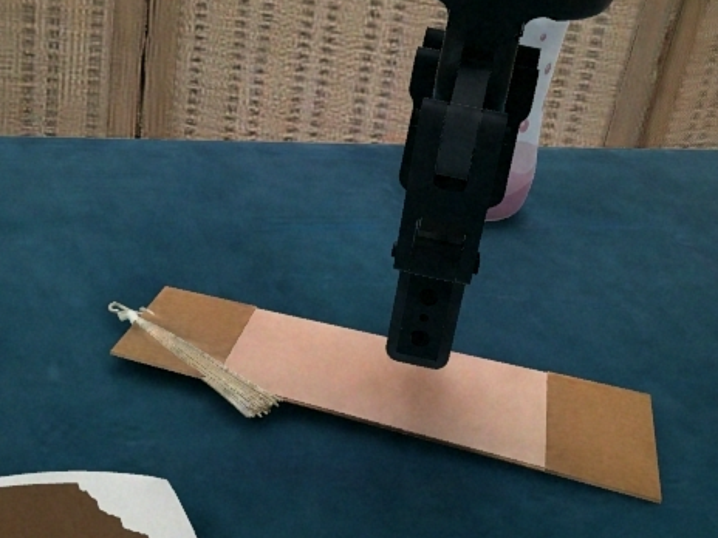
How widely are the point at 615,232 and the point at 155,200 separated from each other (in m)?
0.245

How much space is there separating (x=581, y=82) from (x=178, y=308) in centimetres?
73.1

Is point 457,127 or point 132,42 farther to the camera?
point 132,42

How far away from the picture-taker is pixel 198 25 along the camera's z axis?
3.601 ft

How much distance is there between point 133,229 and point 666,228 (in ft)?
0.964

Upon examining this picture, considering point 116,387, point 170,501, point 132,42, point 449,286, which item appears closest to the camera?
point 170,501

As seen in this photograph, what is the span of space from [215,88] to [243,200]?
58.8cm

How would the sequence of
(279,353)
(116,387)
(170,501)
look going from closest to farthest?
(170,501) → (116,387) → (279,353)

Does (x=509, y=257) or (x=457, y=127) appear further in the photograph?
(x=509, y=257)

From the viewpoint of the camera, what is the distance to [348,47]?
1.097m

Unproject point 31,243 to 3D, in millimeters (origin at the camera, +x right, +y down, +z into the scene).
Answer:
(-143, -11, 490)

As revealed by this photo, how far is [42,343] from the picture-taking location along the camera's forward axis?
0.424m

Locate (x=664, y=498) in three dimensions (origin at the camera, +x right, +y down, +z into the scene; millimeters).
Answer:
(110, 83, 404)

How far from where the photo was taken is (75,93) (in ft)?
3.685

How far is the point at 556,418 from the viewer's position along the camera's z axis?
0.431m

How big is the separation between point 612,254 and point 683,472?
0.181m

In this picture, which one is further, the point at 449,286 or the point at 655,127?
the point at 655,127

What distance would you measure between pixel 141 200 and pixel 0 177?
6.9 centimetres

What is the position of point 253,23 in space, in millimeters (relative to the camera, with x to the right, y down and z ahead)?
(-103, -239, 1092)

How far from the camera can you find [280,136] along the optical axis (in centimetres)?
114.5

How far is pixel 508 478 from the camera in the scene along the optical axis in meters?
0.399

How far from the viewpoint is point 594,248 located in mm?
584

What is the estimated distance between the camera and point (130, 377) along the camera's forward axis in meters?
0.414
